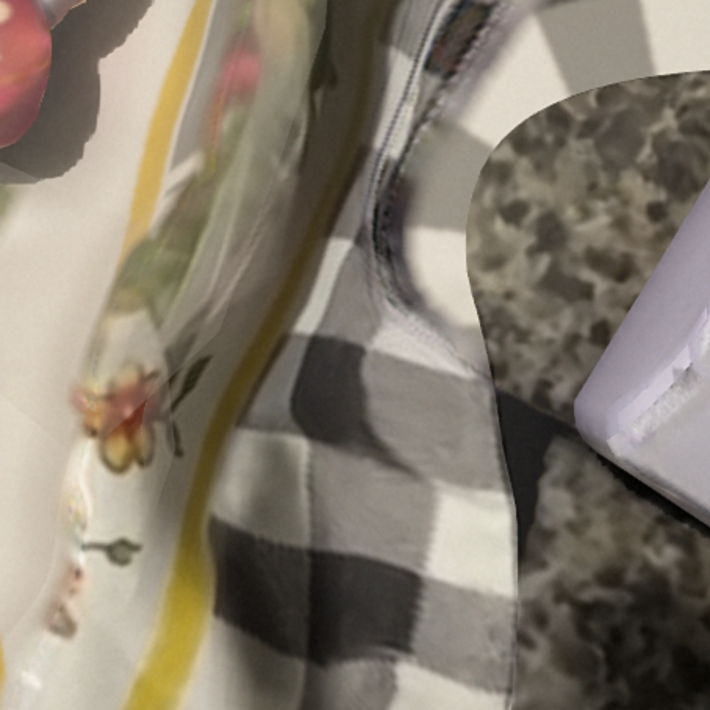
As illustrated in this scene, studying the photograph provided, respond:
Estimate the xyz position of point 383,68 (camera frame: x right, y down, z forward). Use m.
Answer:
(0.005, -0.051, 0.225)

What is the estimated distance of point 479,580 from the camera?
0.222m

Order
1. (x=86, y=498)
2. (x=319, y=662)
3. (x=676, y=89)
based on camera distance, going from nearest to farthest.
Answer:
(x=86, y=498)
(x=319, y=662)
(x=676, y=89)

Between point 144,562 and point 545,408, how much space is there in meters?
0.078

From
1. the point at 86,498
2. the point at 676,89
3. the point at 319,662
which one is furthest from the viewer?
the point at 676,89

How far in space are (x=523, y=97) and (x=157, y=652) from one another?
119 mm

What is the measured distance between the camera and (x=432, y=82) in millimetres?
236

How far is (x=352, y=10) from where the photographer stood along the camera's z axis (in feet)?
0.703

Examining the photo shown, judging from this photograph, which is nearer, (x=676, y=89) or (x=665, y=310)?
(x=665, y=310)

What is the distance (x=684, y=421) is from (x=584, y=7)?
0.095 meters

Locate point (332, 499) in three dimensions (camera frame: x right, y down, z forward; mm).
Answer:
(-4, 26, 227)

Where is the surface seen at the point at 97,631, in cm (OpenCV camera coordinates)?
(-3.8, 4.1, 19.3)

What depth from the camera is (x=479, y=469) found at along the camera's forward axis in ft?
0.728

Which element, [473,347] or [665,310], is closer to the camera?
[665,310]

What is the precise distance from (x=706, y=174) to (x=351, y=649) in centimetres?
10.9

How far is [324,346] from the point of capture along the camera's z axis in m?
0.227

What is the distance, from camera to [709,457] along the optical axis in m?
0.184

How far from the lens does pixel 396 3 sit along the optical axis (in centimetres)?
22.8

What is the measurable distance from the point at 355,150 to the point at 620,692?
4.16 inches

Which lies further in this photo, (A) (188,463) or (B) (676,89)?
(B) (676,89)

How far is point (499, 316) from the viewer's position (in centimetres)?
23.3

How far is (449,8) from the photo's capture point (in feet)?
0.780

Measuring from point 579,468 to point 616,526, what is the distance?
1.2 cm
